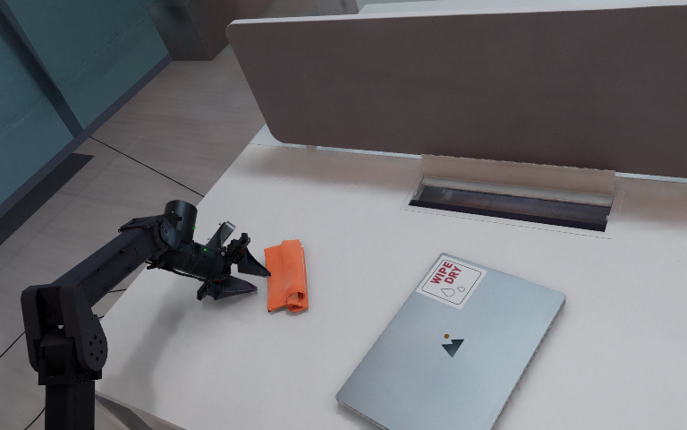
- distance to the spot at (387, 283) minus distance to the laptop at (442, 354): 16.2 centimetres.
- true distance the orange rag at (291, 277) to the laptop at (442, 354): 32.8 centimetres.
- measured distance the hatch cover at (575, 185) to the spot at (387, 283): 39.0 centimetres.
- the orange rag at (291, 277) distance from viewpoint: 109.8 centimetres.
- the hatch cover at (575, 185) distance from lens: 109.0 centimetres.
